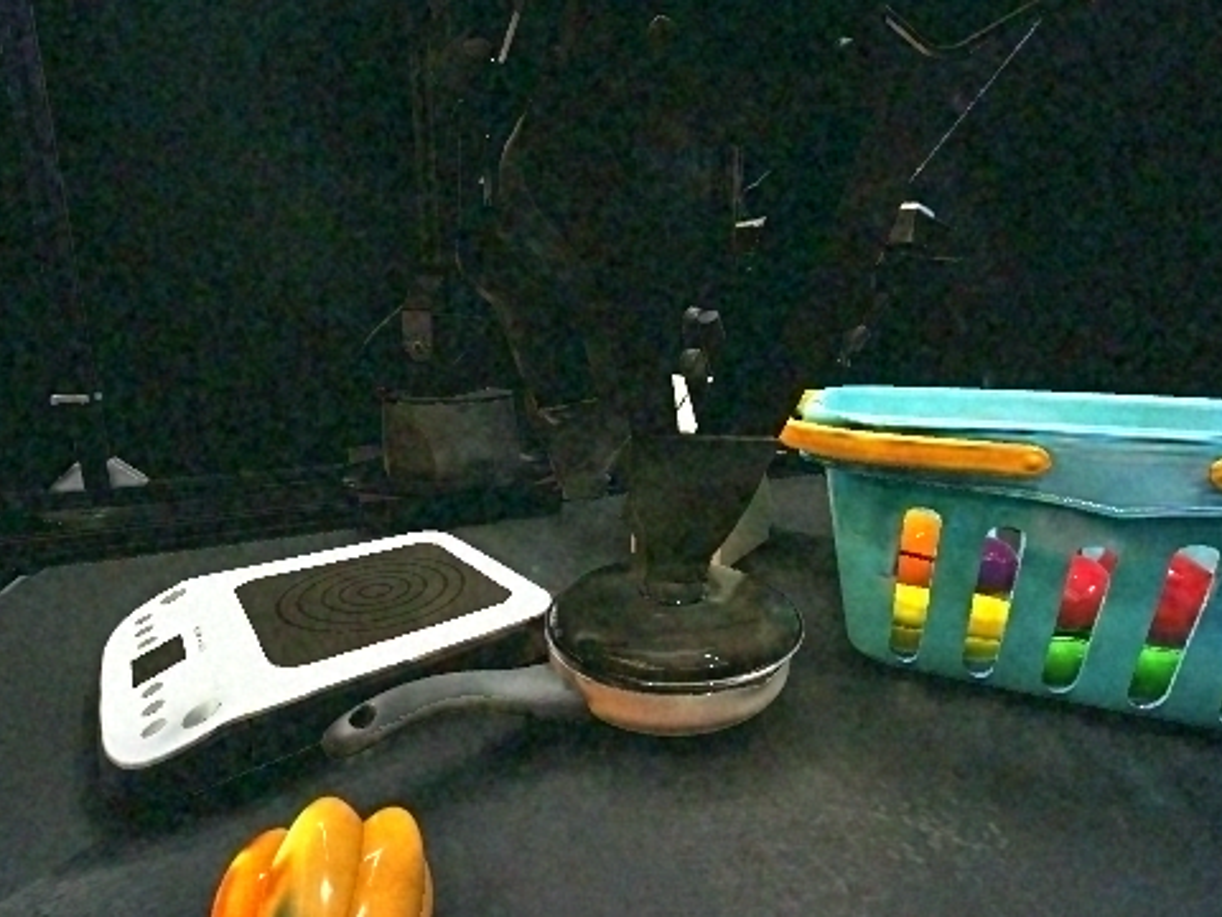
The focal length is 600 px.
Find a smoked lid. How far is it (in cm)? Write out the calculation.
Location: (665, 622)
Opposite edges: (545, 622), (804, 630)
Apparent size = √((804 - 545)² + (630 - 622)²) = 259 px
Actual size ≈ 11.5 cm
Depth = focal length × actual size / apparent size = 600 × 11.5 / 259 = 26.6 cm
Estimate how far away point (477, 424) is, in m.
0.541
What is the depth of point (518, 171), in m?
0.070
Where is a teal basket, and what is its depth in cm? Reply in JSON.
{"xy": [1052, 464], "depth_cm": 22.7}
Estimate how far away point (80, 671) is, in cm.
29.9
